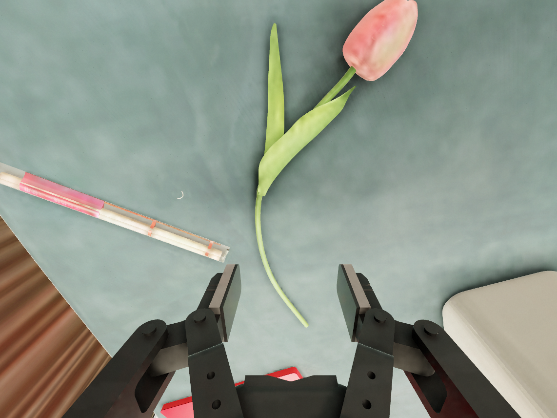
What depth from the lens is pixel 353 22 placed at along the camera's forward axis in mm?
166

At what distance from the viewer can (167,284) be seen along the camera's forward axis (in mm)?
258

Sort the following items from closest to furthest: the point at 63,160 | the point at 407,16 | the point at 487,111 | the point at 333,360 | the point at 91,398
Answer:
the point at 91,398, the point at 407,16, the point at 487,111, the point at 63,160, the point at 333,360

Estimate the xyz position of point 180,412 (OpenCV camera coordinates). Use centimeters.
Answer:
(-13.9, 29.0, 33.7)

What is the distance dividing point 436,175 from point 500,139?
0.05m

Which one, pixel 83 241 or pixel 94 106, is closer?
pixel 94 106

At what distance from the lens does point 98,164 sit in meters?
0.21

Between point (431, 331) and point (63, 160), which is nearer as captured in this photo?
point (431, 331)

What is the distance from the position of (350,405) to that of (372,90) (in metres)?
0.19

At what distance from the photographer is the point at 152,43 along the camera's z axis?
17.4cm

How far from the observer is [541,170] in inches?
7.91

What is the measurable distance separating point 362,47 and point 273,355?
328 mm

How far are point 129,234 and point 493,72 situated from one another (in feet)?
1.09

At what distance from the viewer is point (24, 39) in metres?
0.18

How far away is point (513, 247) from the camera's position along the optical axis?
0.759 feet

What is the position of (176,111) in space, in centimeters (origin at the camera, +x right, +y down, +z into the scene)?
(-7.8, -7.5, 19.1)

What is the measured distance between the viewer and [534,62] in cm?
17.1

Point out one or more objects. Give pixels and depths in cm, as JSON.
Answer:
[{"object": "pink tulip", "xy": [390, 34], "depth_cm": 14.0}]
